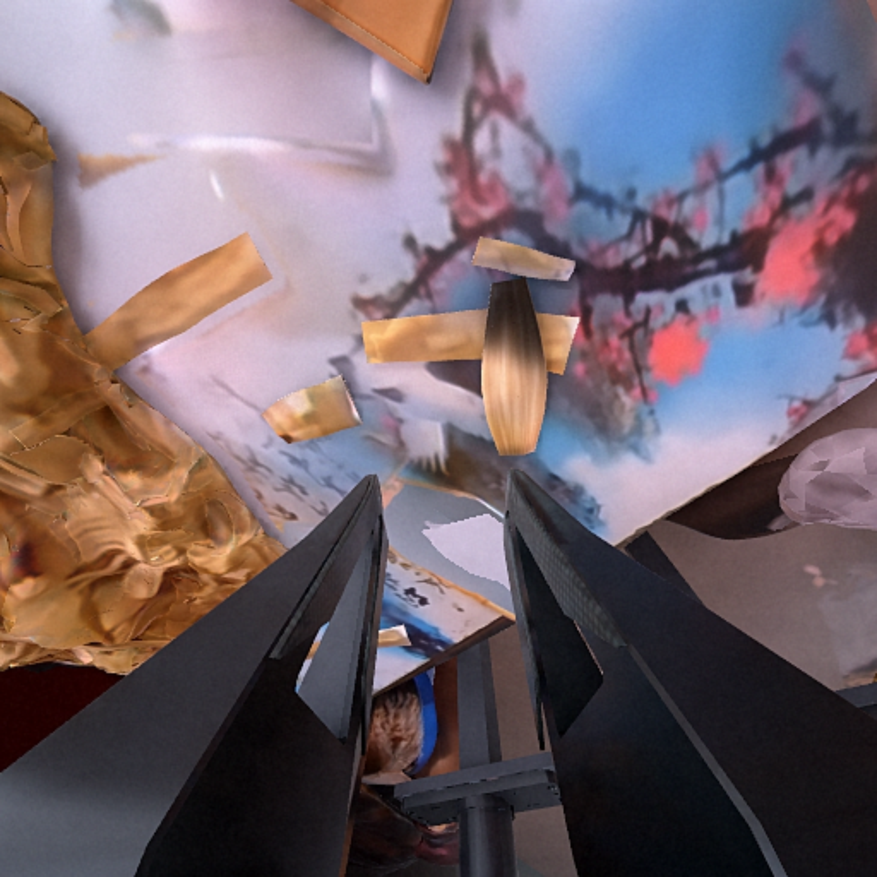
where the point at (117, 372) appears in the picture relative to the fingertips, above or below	above
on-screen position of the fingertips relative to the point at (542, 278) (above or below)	below
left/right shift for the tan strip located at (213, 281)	left by 4in
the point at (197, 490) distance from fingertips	7in
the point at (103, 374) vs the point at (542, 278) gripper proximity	the point at (542, 278)
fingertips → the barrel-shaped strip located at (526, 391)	4in
